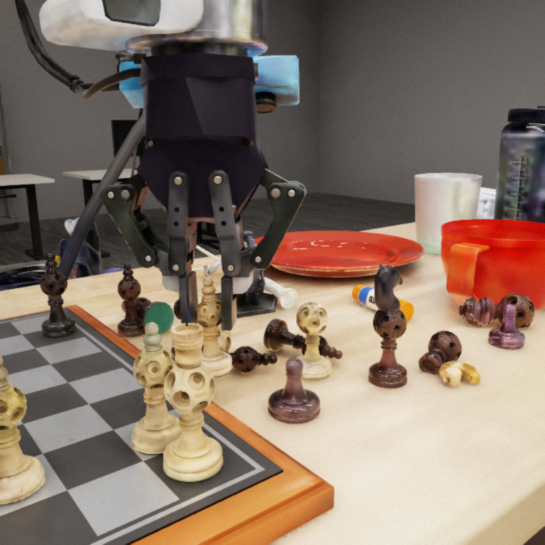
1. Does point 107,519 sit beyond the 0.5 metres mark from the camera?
no
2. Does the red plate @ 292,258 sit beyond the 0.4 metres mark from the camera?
yes
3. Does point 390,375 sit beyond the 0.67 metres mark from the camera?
no
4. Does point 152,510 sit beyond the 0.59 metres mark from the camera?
no
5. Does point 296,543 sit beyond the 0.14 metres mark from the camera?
yes
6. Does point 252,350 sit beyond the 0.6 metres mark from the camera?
no
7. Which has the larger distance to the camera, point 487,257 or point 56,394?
point 487,257
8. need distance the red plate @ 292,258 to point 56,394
0.491 metres
